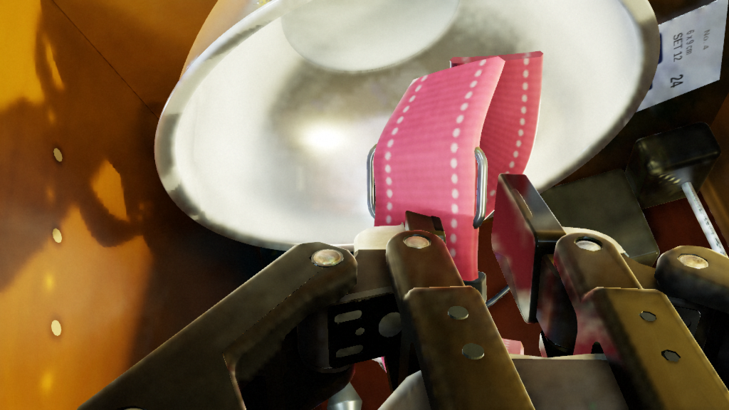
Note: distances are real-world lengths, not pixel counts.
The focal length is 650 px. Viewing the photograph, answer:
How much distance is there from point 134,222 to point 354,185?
0.119 meters

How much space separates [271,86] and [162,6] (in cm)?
6.3

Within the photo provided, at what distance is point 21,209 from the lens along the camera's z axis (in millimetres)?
200

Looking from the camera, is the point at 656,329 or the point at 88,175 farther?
the point at 88,175

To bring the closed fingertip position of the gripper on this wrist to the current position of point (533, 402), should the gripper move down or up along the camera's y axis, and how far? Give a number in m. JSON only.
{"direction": "down", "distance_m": 0.026}

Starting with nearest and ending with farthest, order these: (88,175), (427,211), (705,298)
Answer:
(705,298) → (427,211) → (88,175)

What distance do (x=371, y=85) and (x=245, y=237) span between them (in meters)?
0.103

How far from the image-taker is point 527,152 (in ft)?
0.576

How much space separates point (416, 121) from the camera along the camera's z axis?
0.143 meters

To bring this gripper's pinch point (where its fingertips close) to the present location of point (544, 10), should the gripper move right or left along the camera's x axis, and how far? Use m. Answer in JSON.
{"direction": "right", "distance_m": 0.054}

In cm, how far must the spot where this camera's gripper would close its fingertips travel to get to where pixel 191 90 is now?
9.4

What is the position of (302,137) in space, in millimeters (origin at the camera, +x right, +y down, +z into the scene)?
(-32, -35, 336)

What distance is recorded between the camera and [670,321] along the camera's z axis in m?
0.097

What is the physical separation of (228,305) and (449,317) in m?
0.035

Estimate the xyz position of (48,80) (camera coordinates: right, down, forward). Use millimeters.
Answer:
(-115, -46, 237)

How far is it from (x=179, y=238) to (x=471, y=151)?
0.712 ft

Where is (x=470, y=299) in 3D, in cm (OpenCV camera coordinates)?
(1.6, 1.5, 10.1)

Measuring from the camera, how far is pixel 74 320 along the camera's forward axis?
211 mm

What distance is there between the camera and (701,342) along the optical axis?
0.124 m

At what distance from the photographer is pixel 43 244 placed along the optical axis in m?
0.206

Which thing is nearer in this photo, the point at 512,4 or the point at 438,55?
the point at 512,4

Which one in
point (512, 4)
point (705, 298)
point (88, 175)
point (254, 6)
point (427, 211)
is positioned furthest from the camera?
point (512, 4)

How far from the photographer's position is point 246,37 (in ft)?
0.623

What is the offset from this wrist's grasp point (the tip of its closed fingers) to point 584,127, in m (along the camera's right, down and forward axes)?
(0.076, -0.037, 0.128)

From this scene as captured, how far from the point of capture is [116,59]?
292mm

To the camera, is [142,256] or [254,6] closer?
[254,6]

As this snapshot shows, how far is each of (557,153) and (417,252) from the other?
0.213 metres
